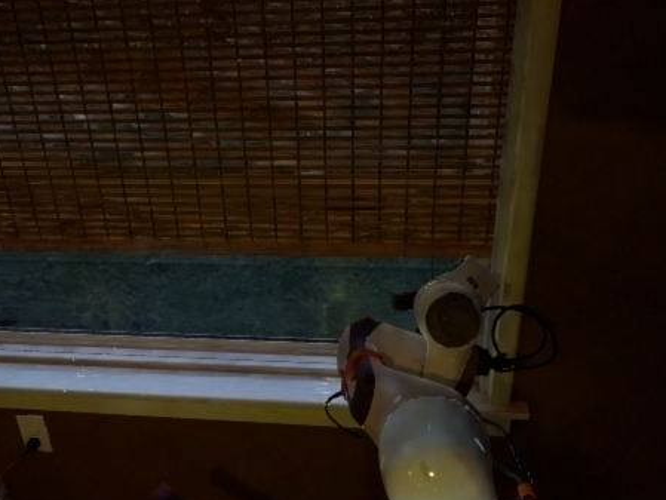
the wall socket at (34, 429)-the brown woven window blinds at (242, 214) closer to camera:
brown woven window blinds
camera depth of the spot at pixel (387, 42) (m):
1.16
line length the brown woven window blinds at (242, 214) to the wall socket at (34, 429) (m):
0.81
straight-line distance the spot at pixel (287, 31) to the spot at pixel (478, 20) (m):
0.32
